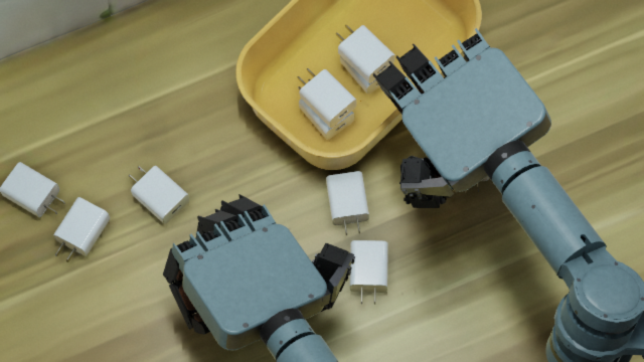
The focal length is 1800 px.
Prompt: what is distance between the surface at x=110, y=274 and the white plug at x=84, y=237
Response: around 0.04 m

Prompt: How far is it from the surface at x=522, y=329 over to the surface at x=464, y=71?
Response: around 0.29 m

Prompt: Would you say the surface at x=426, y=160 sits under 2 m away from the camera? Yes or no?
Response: yes

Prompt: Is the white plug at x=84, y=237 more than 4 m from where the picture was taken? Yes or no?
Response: no

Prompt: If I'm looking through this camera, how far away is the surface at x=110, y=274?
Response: around 1.78 m

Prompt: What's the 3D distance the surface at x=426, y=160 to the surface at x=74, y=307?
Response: around 0.40 m

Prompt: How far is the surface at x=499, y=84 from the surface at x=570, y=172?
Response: around 0.25 m

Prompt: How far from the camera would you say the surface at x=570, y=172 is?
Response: around 1.80 m

